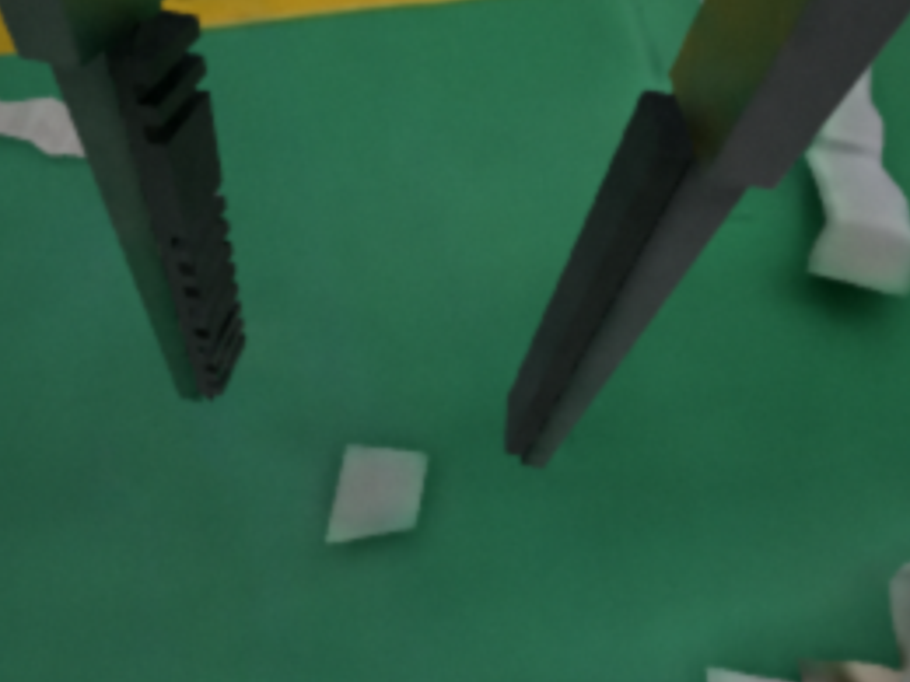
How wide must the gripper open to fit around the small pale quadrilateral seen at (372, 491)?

23mm

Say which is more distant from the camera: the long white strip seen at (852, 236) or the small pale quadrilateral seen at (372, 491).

the long white strip

